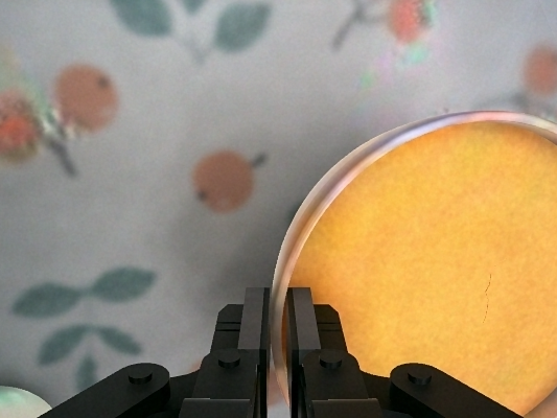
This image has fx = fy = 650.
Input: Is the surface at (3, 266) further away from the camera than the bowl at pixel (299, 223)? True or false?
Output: true
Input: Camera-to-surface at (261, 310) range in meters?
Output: Maybe 0.166 metres.
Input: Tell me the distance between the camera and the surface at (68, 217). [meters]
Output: Maybe 0.248 metres.
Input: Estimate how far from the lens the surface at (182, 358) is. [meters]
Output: Around 0.278 metres.
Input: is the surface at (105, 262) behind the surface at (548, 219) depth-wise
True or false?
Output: true
